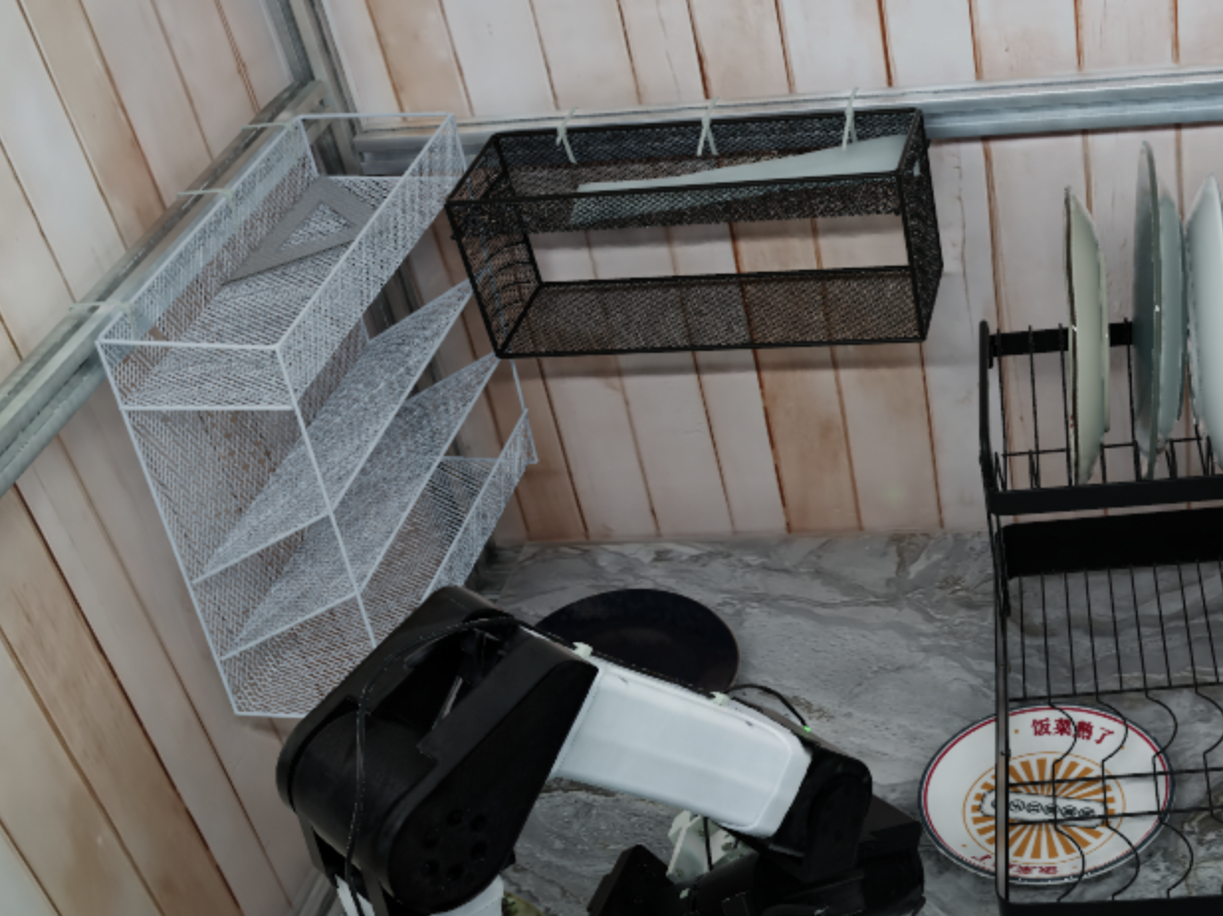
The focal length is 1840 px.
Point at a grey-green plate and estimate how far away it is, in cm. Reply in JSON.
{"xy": [1150, 330], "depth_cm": 127.0}
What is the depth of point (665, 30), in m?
1.357
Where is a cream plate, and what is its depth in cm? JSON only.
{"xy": [1085, 437], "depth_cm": 113.9}
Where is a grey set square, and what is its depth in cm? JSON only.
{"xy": [345, 207], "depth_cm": 130.5}
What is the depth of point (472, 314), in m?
1.528
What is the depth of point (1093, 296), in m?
1.120
